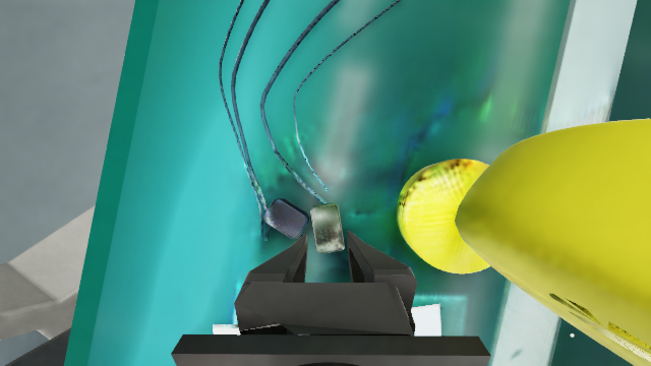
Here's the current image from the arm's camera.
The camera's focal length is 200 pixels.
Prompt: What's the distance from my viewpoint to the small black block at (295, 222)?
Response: 176mm

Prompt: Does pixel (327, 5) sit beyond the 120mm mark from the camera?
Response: yes

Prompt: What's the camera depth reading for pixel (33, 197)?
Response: 987mm

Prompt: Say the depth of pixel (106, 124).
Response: 979mm

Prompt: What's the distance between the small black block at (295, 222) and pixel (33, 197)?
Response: 1635mm

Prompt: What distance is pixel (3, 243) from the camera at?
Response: 991mm

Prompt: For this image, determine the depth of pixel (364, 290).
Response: 87mm

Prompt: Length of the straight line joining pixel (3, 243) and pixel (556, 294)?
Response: 1935mm

